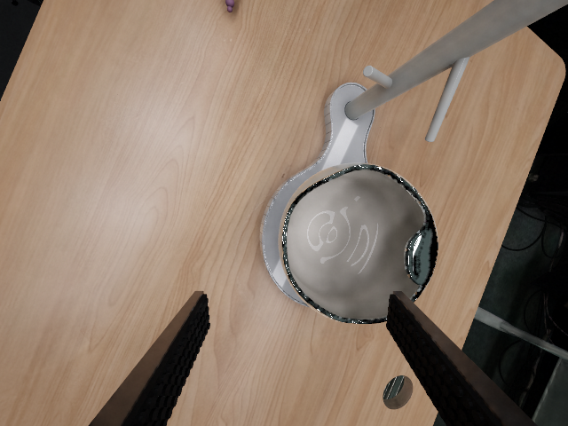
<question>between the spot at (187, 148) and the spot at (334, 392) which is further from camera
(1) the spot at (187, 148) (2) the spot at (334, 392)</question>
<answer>2</answer>
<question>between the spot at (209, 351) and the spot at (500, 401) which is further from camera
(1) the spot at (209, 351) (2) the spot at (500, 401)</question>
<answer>1</answer>
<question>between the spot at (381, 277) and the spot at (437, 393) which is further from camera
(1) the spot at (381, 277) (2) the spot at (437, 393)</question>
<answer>1</answer>
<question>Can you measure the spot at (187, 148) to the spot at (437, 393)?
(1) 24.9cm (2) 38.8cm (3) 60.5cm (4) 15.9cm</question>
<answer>1</answer>
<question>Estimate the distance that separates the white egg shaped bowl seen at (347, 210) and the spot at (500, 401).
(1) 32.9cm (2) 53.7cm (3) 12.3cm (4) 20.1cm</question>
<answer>4</answer>
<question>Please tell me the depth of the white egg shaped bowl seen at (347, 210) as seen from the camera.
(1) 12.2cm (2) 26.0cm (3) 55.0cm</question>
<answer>2</answer>
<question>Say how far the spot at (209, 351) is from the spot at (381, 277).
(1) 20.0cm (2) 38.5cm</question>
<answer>1</answer>
